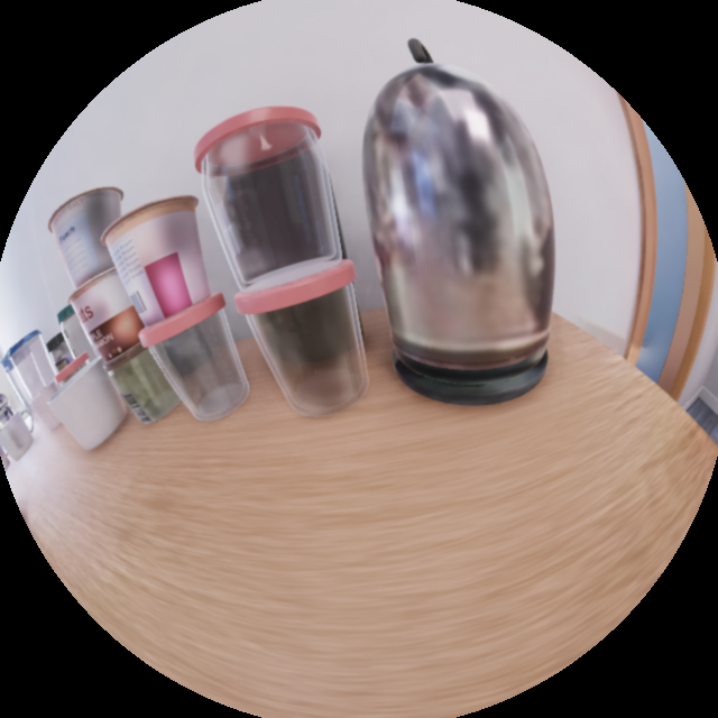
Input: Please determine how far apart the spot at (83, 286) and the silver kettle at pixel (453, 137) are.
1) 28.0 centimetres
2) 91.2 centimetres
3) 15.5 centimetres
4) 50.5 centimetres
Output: 1
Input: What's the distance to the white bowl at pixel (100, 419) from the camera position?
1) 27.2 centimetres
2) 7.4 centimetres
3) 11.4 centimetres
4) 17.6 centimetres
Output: 4
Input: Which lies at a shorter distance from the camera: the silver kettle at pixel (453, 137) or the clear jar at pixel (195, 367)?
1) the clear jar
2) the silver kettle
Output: 2
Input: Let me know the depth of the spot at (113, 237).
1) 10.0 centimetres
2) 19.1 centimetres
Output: 1
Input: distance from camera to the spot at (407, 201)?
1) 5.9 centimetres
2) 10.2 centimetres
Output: 2
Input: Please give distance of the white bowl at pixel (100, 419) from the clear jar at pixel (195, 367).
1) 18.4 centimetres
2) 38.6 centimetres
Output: 1
